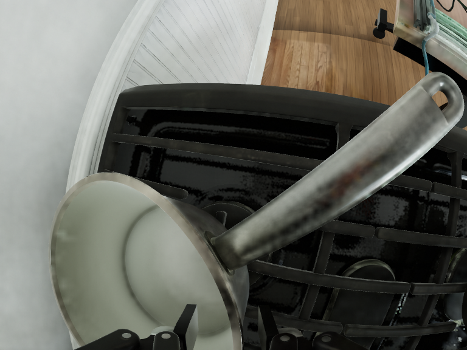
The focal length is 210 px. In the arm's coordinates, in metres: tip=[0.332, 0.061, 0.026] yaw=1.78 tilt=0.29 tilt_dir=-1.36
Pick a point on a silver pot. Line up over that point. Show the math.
Silver pot: pixel (151, 275)
Spot straight below the gripper: (248, 286)
Offset right in the image ≈ -0.110 m
Offset up in the image ≈ -0.005 m, ignoring height (the point only appears above the landing spot because of the viewpoint)
Image right, in the arm's axes = (cos(yaw), sin(yaw)) = (cos(1.78), sin(1.78)) = (-0.208, 0.978)
Image up, in the arm's axes = (-sin(yaw), cos(yaw)) = (-0.978, -0.208)
Move = offset right * image right + offset up * image up = -0.110 * (-0.208, 0.978) + (-0.005) * (-0.978, -0.208) = (0.028, -0.107) m
Target = tip + move = (0.332, 0.061) + (0.028, -0.107) = (0.360, -0.046) m
Distance to move = sqrt(0.028^2 + (-0.107)^2) = 0.111 m
Lined up already (within 0.02 m)? 0.111 >= 0.02, so no
